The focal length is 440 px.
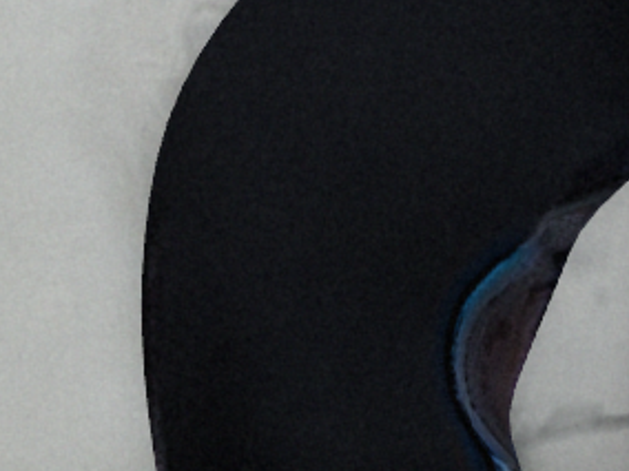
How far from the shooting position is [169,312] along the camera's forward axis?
8.2cm

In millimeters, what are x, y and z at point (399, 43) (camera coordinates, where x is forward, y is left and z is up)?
(68, -13, 29)

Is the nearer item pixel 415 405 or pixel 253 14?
pixel 253 14

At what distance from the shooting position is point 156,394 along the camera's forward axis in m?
0.086

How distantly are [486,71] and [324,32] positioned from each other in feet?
0.086

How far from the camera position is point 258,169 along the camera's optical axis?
0.075 meters

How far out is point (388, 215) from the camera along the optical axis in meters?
0.080

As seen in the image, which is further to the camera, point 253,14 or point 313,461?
point 313,461

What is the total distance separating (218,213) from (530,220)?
5.7 centimetres

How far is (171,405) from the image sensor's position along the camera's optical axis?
87mm

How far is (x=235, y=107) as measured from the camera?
0.232 ft

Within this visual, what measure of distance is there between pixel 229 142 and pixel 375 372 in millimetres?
53

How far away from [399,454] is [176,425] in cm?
4.6

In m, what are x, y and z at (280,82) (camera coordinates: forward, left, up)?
(0.070, 0.006, 0.024)

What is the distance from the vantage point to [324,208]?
0.258 feet

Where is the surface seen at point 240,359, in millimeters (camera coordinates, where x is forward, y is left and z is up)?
(86, 15, -25)

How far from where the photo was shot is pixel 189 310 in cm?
8.3

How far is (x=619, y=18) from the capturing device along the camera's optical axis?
0.220ft

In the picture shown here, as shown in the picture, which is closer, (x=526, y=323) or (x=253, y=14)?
(x=253, y=14)

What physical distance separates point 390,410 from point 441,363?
1.4 centimetres

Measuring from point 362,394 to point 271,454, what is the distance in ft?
0.076
